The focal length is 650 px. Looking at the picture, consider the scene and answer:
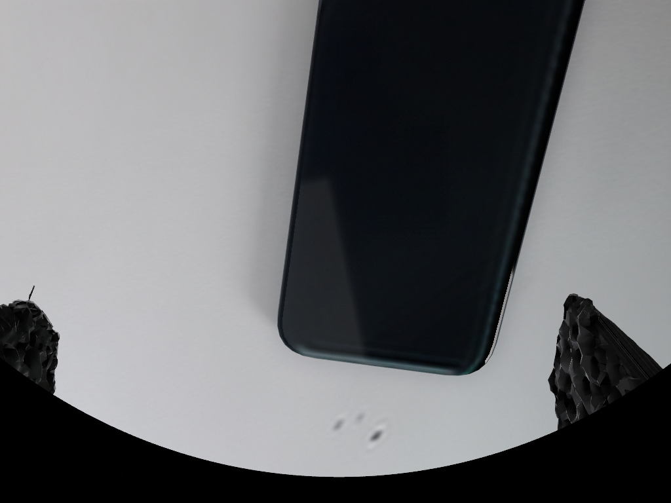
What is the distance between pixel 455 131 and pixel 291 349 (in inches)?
3.77

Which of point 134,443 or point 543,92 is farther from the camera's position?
point 543,92

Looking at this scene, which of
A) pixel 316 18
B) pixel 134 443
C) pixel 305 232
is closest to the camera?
pixel 134 443

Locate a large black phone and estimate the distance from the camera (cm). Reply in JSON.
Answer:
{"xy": [418, 253], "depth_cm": 22.4}

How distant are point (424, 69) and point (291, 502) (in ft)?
0.657

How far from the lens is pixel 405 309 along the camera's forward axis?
23.1 centimetres

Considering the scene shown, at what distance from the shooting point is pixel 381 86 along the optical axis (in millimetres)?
206

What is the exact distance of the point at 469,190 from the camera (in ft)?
0.712

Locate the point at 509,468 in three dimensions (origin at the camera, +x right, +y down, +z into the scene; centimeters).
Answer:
(0.4, 0.6, 1.7)

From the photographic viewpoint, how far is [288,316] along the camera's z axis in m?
0.232

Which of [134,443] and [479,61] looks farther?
[479,61]

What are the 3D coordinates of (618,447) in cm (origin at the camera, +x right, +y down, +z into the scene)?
(0.7, 0.5, 1.6)

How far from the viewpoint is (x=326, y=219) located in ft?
0.723

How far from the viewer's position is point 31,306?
11.2 cm

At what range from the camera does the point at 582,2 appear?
0.198 m

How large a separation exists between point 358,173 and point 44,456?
20.2 centimetres

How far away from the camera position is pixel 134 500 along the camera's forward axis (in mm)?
17

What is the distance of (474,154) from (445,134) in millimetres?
12
